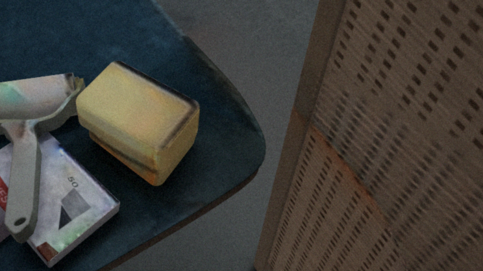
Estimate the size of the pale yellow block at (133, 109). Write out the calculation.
Real size ≈ 11.0 cm
Opposite edges: (89, 84), (187, 141)
Size in pixels = √((187 - 89)² + (141 - 84)²) = 113 px
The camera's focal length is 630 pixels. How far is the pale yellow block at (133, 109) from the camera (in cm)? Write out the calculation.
Depth = focal length × real size / size in pixels = 630 × 11.0 / 113 = 61.3 cm
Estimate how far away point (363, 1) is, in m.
0.618
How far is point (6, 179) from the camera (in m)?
0.600
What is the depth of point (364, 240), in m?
0.856
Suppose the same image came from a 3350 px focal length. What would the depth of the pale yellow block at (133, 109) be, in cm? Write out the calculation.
Depth = focal length × real size / size in pixels = 3350 × 11.0 / 113 = 326.1 cm
